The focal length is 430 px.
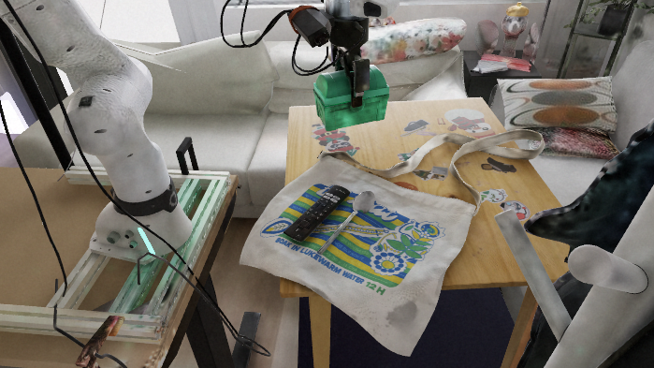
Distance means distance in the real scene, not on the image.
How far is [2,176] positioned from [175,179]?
0.563m

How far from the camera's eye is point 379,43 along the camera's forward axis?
220.2 centimetres

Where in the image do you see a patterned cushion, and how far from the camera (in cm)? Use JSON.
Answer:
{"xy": [523, 95], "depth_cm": 196.7}

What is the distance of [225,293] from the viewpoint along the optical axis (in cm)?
183.2

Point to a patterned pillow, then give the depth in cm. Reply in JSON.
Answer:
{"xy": [414, 39], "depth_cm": 216.6}

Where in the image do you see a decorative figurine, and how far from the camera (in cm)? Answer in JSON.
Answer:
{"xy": [514, 17], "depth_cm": 224.4}

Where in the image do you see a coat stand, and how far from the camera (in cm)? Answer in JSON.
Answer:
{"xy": [605, 322], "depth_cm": 28.8}

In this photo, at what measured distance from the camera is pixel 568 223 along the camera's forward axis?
0.317 m

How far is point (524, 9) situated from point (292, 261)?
2138 millimetres

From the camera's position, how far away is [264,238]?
0.740 meters

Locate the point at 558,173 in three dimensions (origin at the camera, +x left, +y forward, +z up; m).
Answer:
(-0.911, 1.711, 0.040)

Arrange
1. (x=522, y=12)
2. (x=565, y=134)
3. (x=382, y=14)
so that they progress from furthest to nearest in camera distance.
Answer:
(x=522, y=12), (x=565, y=134), (x=382, y=14)

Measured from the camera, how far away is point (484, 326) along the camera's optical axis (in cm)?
118.8

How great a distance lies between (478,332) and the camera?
1172mm

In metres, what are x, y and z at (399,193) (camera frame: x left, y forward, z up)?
(-0.135, 0.803, -0.017)

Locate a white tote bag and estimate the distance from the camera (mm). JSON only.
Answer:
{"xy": [377, 248], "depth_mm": 701}

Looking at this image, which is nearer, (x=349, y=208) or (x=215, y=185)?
(x=349, y=208)

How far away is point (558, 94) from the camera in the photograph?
75.92 inches

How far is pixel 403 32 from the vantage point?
219.4cm

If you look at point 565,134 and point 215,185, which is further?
point 565,134

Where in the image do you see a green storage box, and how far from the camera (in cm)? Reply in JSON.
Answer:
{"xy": [332, 112], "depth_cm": 85.2}

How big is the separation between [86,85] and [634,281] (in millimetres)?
783

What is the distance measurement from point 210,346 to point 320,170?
24.98 inches
